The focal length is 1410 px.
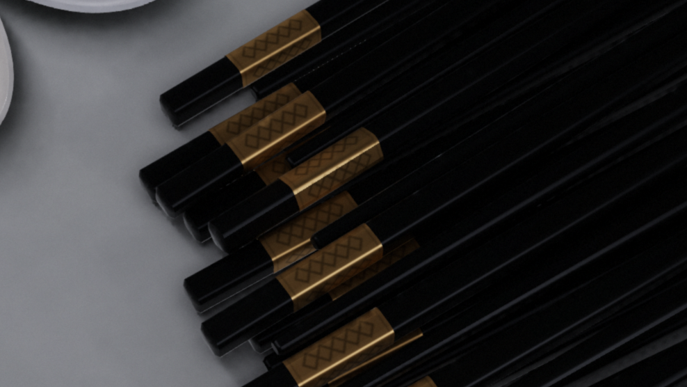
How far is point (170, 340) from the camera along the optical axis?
0.304 meters

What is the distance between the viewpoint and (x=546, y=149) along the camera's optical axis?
0.315 metres

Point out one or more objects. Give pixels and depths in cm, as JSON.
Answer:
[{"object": "chopstick", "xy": [504, 251], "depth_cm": 29.9}]

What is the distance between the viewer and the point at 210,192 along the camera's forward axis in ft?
1.014

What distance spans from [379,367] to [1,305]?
85 millimetres

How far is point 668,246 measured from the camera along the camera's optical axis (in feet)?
0.988

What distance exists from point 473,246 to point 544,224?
1.7cm

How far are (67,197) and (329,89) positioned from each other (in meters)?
0.064

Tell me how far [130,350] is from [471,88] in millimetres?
96

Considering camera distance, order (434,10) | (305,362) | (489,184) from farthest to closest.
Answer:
(434,10)
(489,184)
(305,362)

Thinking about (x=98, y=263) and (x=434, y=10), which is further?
(x=434, y=10)

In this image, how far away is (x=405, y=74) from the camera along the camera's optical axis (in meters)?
0.331

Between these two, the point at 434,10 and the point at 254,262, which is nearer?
the point at 254,262

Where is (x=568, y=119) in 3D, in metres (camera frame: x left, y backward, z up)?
(-0.051, -0.316, 0.017)

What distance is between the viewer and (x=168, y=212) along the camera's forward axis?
30.6 centimetres

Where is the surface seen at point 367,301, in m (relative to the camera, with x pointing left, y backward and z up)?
(-0.005, -0.294, -0.023)

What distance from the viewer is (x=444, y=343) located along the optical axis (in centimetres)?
29.1

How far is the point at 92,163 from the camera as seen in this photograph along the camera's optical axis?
32.4 centimetres
